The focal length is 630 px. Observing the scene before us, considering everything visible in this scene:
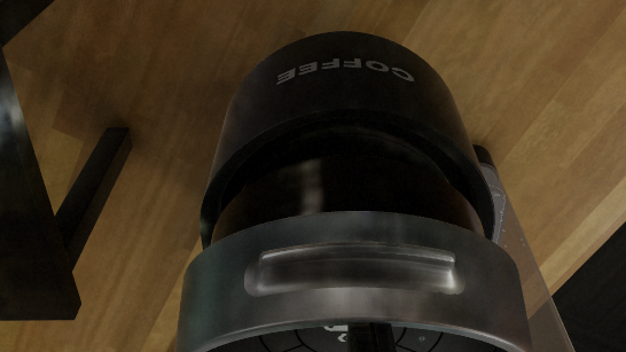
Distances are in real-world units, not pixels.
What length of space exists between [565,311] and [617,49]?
1346 millimetres

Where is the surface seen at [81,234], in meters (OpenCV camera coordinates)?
(-0.160, 0.041, 0.434)

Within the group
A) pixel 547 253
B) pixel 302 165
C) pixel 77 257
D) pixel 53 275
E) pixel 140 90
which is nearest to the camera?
pixel 302 165

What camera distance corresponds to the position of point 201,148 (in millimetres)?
555

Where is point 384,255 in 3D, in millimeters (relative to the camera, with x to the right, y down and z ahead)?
(19, 21, 162)

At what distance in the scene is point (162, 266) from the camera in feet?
2.074

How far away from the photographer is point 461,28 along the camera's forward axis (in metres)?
0.493

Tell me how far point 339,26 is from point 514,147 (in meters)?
0.190

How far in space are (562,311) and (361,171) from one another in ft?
5.443

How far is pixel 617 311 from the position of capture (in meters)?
1.683

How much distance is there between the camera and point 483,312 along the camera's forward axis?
0.174 meters

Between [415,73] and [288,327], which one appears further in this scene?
[415,73]

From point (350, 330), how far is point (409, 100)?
11.1cm

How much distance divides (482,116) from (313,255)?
1.330ft

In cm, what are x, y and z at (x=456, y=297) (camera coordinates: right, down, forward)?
(4.0, 3.3, 17.2)

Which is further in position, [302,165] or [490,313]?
[302,165]

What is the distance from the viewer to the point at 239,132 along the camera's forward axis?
0.812ft

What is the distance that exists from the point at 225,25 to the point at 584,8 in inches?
10.94

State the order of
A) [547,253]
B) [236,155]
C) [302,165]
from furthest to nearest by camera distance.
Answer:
1. [547,253]
2. [236,155]
3. [302,165]

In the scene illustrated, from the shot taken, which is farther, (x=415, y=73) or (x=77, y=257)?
(x=77, y=257)

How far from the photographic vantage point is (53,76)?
0.519 metres

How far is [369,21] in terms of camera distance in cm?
49.0

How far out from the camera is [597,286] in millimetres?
1633
